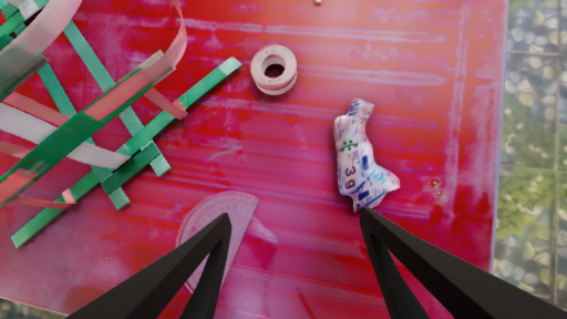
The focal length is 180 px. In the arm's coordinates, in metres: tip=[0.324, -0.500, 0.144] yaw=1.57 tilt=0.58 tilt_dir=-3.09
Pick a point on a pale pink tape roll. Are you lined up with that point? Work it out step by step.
Pale pink tape roll: pixel (279, 83)
Where the gripper would land: (295, 202)
Gap right in the image ≈ -0.007 m
Gap up in the image ≈ 0.107 m
Image right, in the arm's axes = (cos(yaw), sin(yaw)) = (cos(1.57), sin(1.57)) = (0.001, 1.000)
Image up, in the arm's axes = (-sin(yaw), cos(yaw)) = (-1.000, 0.001)
Move = gap right × image right + gap up × image up = -0.007 × (0.001, 1.000) + 0.107 × (-1.000, 0.001) = (-0.107, -0.007) m
New position = tip + move = (0.324, -0.500) + (-0.107, -0.007) = (0.217, -0.507) m
Length of the move = √((-0.107)² + (-0.007)²) = 0.107 m
Lined up (within 0.02 m)? 0.107 ≥ 0.02, so no
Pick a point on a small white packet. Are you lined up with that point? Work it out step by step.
Small white packet: pixel (352, 157)
Where the gripper would land: (295, 202)
Gap right in the image ≈ 0.049 m
Gap up in the image ≈ 0.036 m
Image right, in the arm's axes = (cos(yaw), sin(yaw)) = (cos(1.57), sin(1.57)) = (0.001, 1.000)
Image up, in the arm's axes = (-sin(yaw), cos(yaw)) = (-1.000, 0.001)
Move = gap right × image right + gap up × image up = 0.049 × (0.001, 1.000) + 0.036 × (-1.000, 0.001) = (-0.036, 0.049) m
New position = tip + move = (0.324, -0.500) + (-0.036, 0.049) = (0.288, -0.451) m
Length of the move = √((-0.036)² + 0.049²) = 0.061 m
Lined up (within 0.02 m)? 0.061 ≥ 0.02, so no
